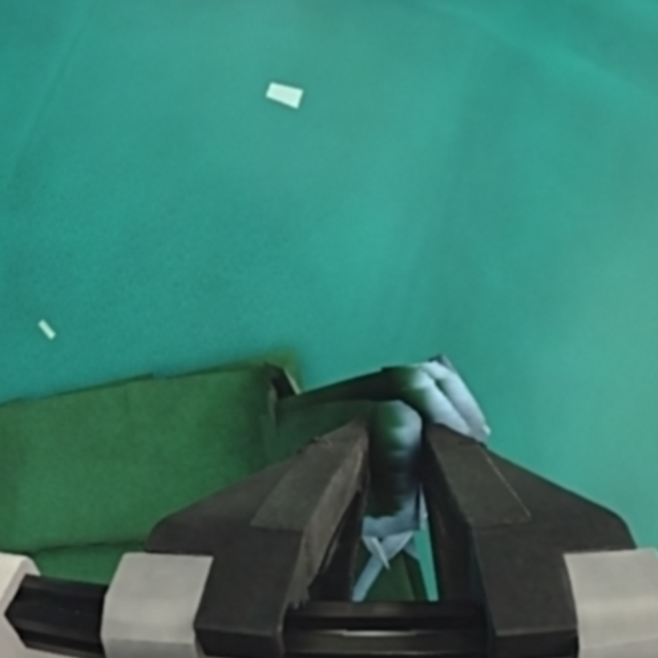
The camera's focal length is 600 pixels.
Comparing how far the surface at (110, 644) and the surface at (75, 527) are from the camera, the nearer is the surface at (110, 644).
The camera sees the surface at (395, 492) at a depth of 14.3 centimeters.
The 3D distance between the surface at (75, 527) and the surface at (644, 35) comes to 45.3 centimeters.
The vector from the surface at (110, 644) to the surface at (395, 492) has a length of 8.6 centimeters.
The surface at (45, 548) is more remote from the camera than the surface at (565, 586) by 21.4 centimeters.
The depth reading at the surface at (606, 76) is 32.0 centimeters.
